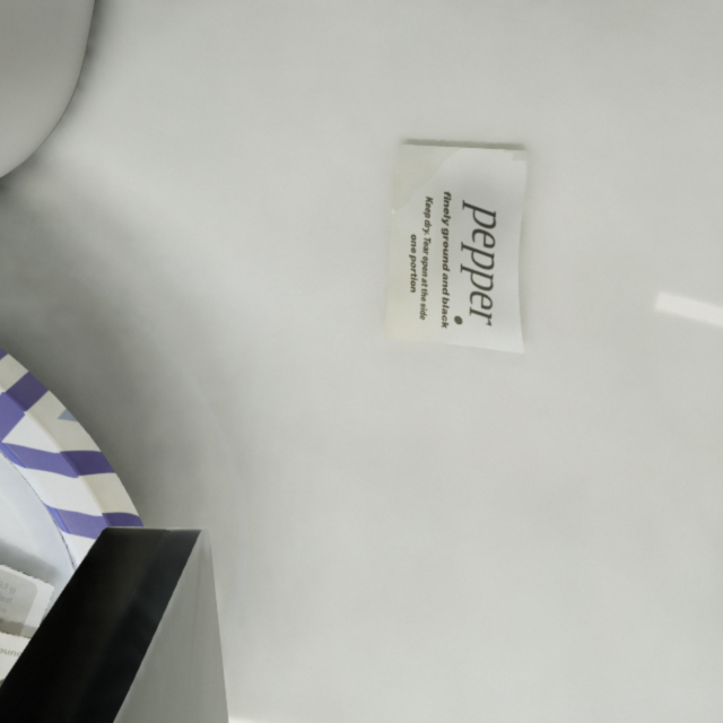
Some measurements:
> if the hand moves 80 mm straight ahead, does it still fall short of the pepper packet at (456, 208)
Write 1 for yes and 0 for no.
1
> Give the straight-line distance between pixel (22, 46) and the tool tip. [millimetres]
Around 122 mm, I'd say.
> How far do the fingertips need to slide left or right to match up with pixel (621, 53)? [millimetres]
About 30 mm to the right, I think.
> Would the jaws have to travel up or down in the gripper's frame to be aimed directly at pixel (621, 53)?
Go up.
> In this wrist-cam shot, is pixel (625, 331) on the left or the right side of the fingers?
Right, I think.
